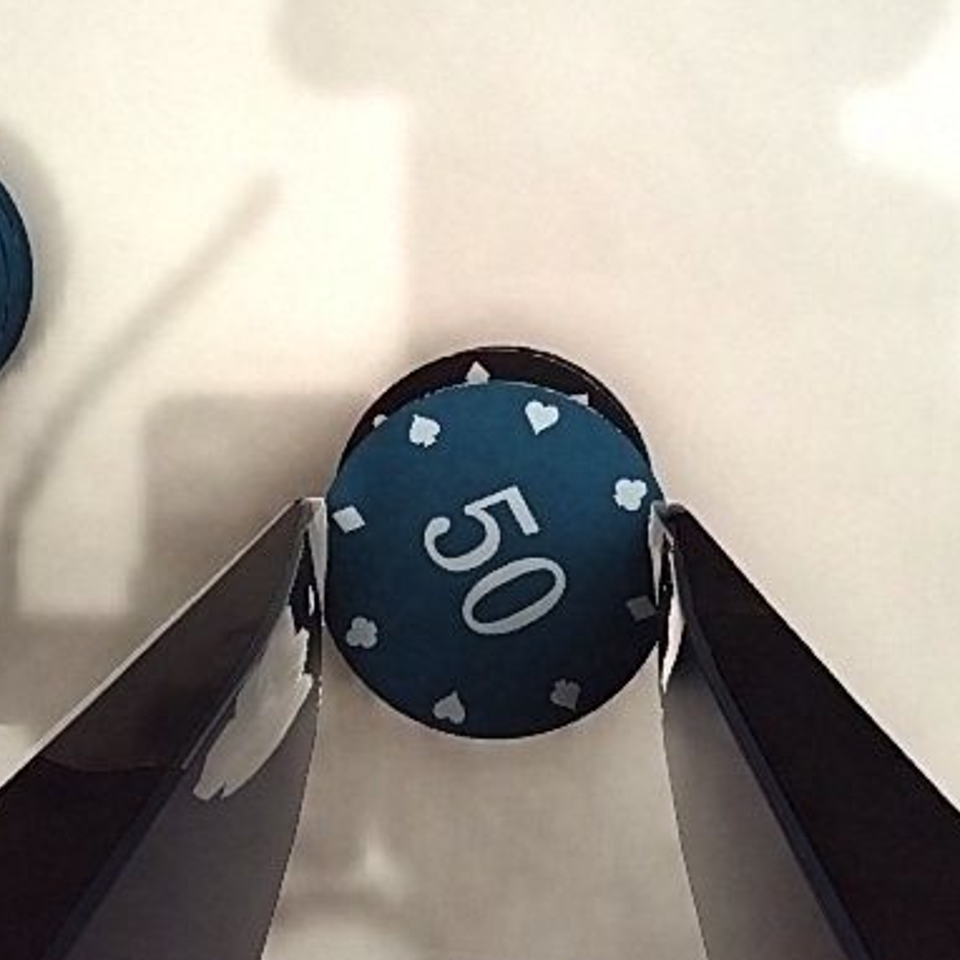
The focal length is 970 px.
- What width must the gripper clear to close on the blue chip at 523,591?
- 3.5 centimeters
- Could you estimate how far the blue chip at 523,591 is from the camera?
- 10.3 centimeters
